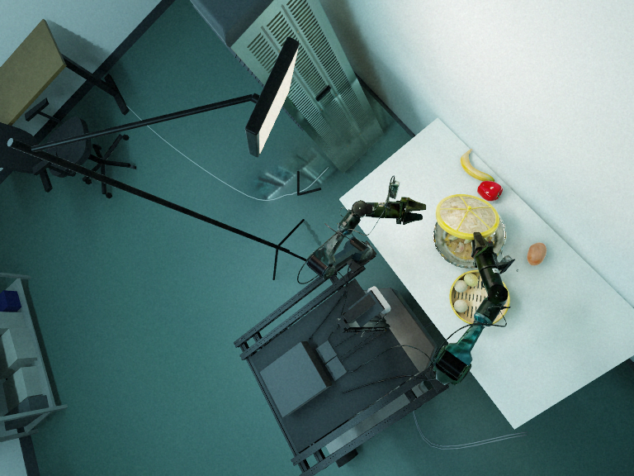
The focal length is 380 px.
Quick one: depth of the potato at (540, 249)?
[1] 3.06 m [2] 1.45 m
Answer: 2
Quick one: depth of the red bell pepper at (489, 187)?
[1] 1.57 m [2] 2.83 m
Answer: 1
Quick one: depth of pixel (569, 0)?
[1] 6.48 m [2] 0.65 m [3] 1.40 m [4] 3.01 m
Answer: 2
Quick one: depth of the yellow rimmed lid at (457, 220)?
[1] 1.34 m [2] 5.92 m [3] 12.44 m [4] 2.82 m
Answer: 1
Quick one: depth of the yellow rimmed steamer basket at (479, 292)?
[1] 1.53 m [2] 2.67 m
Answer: 1
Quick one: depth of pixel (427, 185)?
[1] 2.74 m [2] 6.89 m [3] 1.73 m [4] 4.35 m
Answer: 3
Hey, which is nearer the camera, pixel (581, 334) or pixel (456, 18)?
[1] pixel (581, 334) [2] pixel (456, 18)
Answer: 2
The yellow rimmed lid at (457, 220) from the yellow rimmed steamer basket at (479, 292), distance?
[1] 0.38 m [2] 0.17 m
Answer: 1
